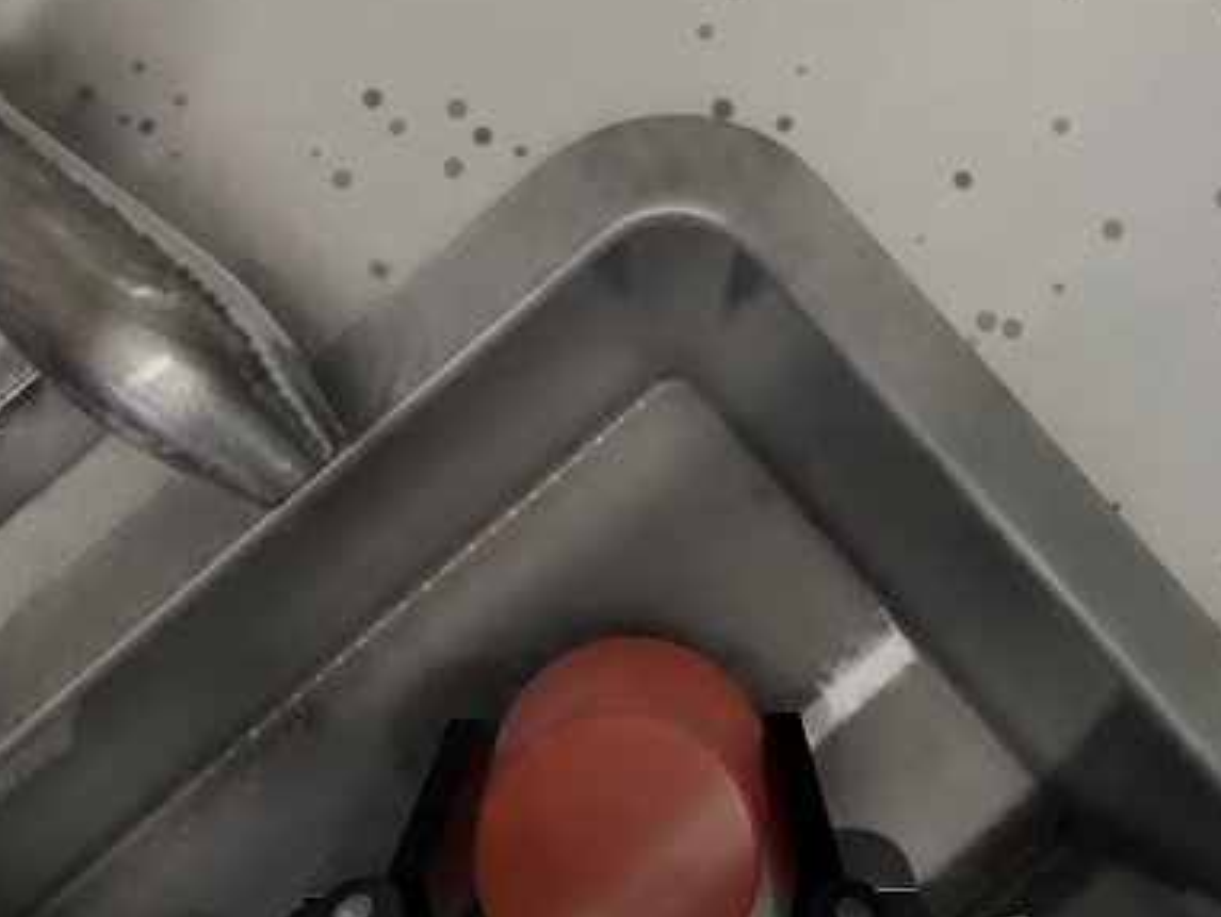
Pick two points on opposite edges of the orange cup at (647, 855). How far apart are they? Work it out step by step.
True size ≈ 4.5 cm
Edge pixels: (473, 837), (763, 867)
Apparent size = √((763 - 473)² + (867 - 837)²) = 292 px
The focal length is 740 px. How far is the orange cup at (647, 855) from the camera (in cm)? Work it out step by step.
Distance = focal length · true size / apparent size = 740 · 4.5 / 292 = 11.4 cm
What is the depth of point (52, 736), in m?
0.110
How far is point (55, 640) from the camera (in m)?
0.105
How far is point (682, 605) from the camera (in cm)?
17.5
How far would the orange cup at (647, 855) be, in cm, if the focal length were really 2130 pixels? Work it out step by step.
Distance = focal length · true size / apparent size = 2130 · 4.5 / 292 = 32.8 cm
